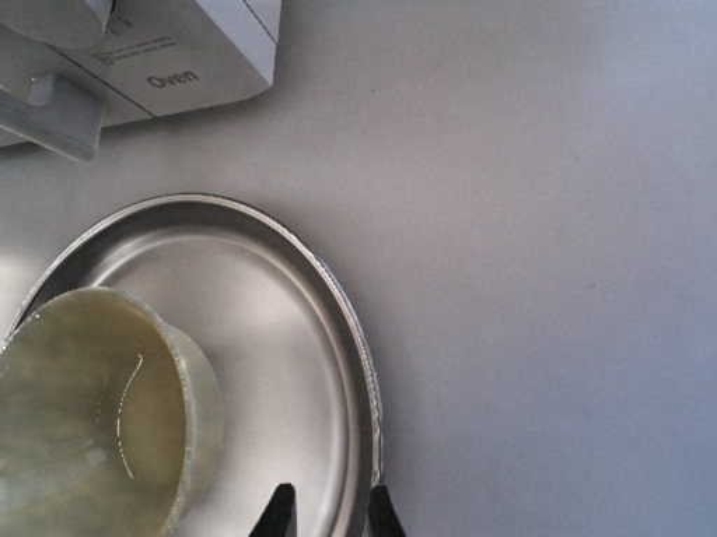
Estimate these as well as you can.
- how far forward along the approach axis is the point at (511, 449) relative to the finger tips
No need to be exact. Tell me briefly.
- 0.04m more.
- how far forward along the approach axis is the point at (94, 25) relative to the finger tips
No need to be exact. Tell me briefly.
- 0.07m more.
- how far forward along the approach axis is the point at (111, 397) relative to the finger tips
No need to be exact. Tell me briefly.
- 0.10m more.
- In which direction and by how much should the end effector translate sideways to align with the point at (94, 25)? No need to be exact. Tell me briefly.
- My estimate is 0.09m left.
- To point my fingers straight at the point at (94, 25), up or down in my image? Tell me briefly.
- Up from the camera's view.
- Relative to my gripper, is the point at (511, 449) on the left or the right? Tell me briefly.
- Right, as far as I can tell.
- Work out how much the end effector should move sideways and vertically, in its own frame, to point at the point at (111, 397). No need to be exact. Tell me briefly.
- It's 0.13m left and 0.02m down in the gripper's frame.
